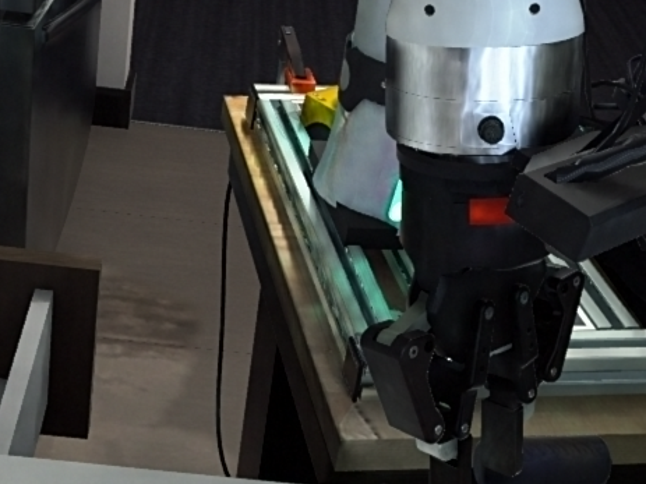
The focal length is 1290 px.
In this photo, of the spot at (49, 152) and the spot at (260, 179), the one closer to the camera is the spot at (260, 179).
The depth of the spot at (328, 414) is 97.9 cm.
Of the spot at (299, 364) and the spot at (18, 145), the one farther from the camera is the spot at (18, 145).
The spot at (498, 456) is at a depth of 66.4 cm.
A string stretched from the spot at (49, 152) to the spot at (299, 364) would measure 112.0 cm.
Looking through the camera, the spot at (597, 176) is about 51.3 cm away.
